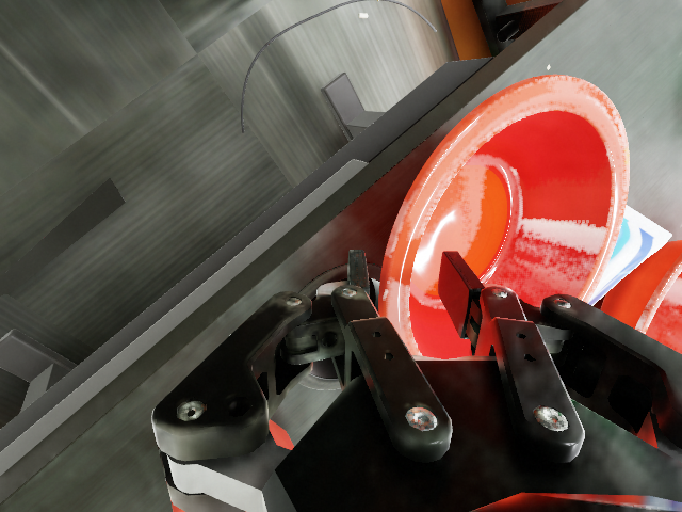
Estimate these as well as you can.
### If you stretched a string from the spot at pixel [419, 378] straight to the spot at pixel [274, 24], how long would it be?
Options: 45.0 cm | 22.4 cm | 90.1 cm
90.1 cm

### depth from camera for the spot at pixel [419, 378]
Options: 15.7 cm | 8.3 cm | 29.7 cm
8.3 cm

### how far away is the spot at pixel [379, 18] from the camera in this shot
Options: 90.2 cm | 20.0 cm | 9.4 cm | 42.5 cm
90.2 cm

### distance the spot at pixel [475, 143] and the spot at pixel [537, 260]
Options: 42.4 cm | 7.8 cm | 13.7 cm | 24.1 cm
13.7 cm

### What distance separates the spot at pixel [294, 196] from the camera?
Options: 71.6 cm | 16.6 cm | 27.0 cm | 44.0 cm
27.0 cm

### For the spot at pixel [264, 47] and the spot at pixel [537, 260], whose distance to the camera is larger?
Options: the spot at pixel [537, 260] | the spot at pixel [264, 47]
the spot at pixel [264, 47]

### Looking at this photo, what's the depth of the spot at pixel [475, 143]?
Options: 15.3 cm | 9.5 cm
15.3 cm

